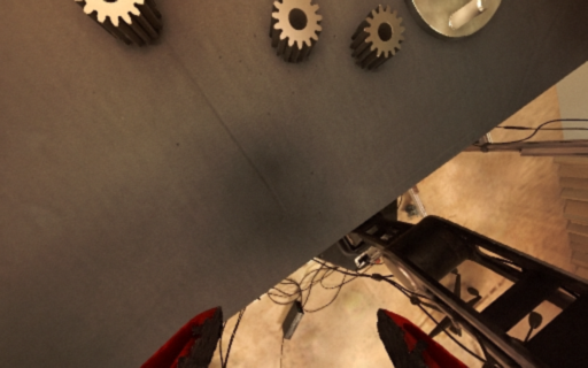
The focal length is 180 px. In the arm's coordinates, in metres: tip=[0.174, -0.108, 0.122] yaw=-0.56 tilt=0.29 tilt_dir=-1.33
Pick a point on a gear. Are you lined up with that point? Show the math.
Gear: pixel (384, 38)
Where the gripper would land: (272, 218)
Gap right in the image ~ 0.110 m
Gap up in the image ~ 0.178 m
Image right, in the arm's axes = (cos(yaw), sin(yaw)) = (cos(-0.56), sin(-0.56)) = (0.847, -0.531)
Image up, in the arm's axes = (-sin(yaw), cos(yaw)) = (0.531, 0.847)
Move = gap right * image right + gap up * image up = 0.110 * (0.847, -0.531) + 0.178 * (0.531, 0.847) = (0.188, 0.092) m
New position = tip + move = (0.174, -0.108) + (0.188, 0.092) = (0.362, -0.016) m
Distance to move = sqrt(0.188**2 + 0.092**2) = 0.209 m
Lined up (within 0.02 m)? 0.209 >= 0.02, so no
